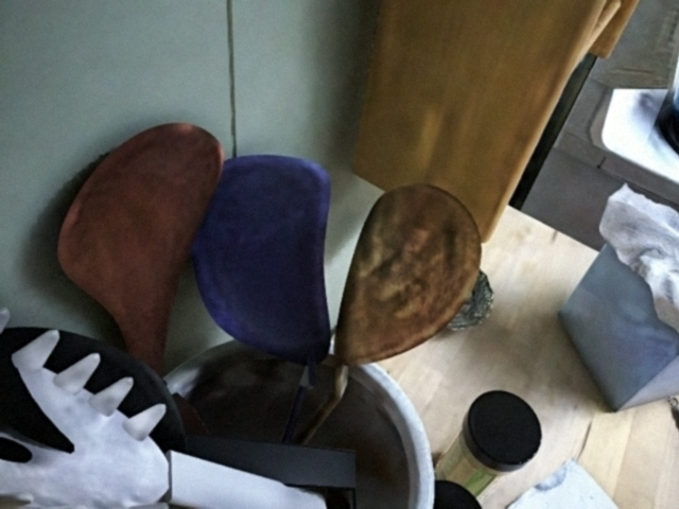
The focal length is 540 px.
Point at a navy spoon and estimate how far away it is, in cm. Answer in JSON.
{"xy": [270, 261], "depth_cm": 23.6}
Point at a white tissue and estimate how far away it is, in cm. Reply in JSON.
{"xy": [666, 259], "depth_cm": 43.0}
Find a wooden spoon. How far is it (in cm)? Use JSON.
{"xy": [389, 261], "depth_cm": 24.2}
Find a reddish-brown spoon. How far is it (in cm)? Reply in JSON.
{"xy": [115, 212], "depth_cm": 16.7}
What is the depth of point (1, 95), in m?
0.124
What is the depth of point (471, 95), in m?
0.268
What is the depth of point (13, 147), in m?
0.133
